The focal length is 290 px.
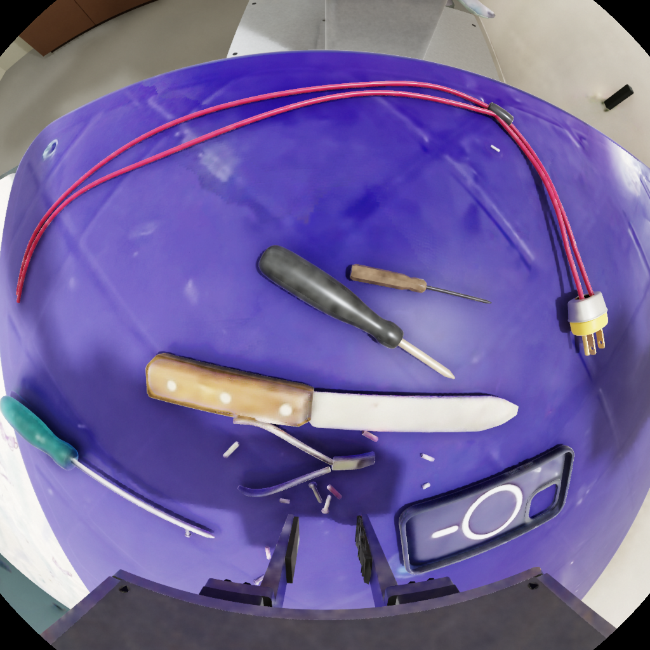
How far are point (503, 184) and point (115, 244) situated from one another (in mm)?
265

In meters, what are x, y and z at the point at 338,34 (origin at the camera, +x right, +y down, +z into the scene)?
(0.019, -0.398, 0.255)

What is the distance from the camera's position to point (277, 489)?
158 millimetres

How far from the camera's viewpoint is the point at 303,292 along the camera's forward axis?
0.14m

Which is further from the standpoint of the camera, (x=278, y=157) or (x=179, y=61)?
(x=179, y=61)

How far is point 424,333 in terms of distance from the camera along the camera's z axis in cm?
16.0

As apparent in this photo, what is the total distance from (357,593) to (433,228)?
292 mm

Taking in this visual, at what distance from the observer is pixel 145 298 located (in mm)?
158

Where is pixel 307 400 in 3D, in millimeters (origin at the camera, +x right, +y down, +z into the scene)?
(-9, 39, 149)

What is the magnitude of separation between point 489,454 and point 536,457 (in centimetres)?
5.1

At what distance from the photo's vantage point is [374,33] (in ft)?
0.81

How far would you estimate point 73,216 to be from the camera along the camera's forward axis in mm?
154

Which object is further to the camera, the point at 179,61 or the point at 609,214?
the point at 179,61

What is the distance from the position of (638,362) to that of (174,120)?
0.45 metres

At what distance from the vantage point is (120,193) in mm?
154

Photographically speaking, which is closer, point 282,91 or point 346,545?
point 282,91

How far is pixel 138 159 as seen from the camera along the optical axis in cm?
15.2
